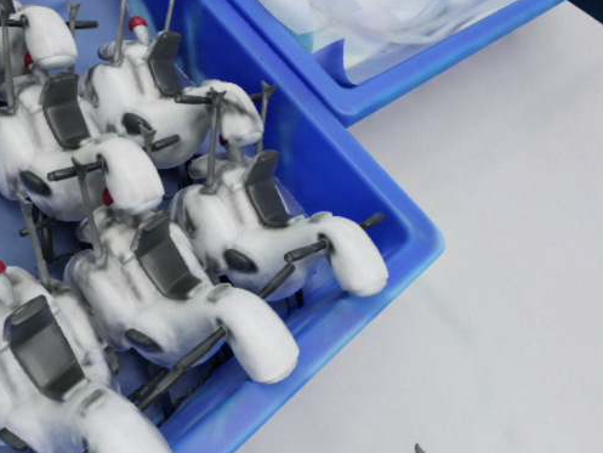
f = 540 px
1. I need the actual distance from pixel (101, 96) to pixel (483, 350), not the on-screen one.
The distance is about 29.5 centimetres.
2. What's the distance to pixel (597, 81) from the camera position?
58.5 centimetres.
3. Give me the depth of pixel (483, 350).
Pixel (483, 350) sits about 39.5 centimetres away.
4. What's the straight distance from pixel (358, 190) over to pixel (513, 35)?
Close to 36.6 centimetres.
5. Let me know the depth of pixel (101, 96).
Maybe 30.4 centimetres.
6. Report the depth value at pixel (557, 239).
Depth: 46.4 centimetres.
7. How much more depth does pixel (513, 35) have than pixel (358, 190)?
Approximately 25.9 centimetres.
